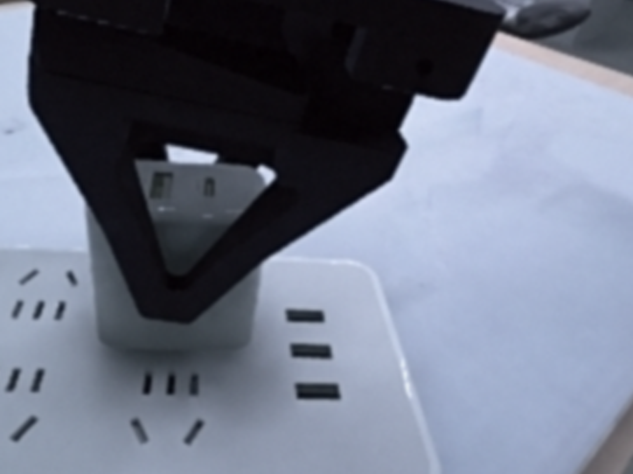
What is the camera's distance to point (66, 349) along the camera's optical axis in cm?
15.6

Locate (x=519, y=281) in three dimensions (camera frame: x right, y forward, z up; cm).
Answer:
(8.7, 26.4, -1.8)

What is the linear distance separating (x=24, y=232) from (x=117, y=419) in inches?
5.02

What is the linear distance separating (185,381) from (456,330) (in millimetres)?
119

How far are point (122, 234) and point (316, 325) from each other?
0.258 ft

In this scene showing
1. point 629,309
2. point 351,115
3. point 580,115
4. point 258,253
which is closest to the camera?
point 351,115

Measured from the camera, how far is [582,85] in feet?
1.570

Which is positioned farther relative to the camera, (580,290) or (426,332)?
(580,290)

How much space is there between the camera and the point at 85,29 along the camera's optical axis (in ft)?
0.260

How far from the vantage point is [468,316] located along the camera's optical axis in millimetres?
241

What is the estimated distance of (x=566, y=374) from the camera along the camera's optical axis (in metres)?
0.225

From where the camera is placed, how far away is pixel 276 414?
0.153 meters

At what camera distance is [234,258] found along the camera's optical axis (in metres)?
0.130

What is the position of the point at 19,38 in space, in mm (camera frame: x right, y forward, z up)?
(-229, 397, 153)

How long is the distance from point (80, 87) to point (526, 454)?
177mm

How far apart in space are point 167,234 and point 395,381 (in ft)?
0.261

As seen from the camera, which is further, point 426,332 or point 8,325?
point 426,332

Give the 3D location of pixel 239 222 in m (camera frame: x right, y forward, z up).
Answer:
(-0.018, 0.129, 0.004)

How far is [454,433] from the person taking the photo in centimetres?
19.6

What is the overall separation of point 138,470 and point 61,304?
6.1 centimetres

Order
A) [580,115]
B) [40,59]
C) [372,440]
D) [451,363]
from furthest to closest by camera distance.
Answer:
[580,115] > [451,363] > [372,440] > [40,59]

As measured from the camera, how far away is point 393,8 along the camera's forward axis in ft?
0.236

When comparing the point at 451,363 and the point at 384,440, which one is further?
the point at 451,363
